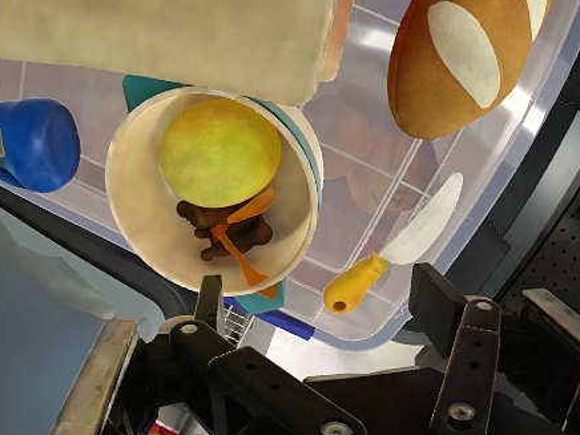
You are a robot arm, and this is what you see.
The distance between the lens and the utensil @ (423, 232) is 27 centimetres.
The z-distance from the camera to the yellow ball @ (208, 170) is 21 centimetres.
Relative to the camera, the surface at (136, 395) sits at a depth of 10 centimetres.
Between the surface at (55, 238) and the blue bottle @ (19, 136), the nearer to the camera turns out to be the blue bottle @ (19, 136).
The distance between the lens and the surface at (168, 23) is 14 centimetres.
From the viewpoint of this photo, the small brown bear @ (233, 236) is 27 centimetres away.
